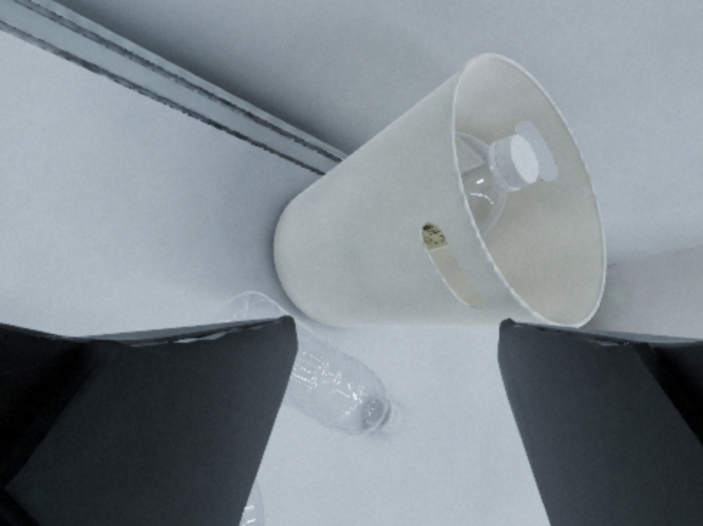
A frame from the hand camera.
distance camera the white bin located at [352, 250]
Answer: ~282 millimeters
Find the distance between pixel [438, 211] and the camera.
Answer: ~206 millimeters
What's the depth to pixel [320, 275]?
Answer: ~331 millimeters
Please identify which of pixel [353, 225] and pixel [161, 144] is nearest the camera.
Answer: pixel [353, 225]
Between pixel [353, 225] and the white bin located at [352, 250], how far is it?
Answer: ~19 millimeters
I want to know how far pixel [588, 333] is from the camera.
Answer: ~62 millimeters
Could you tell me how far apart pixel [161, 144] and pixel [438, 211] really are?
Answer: ~270 millimeters
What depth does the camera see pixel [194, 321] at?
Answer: ~349 millimeters
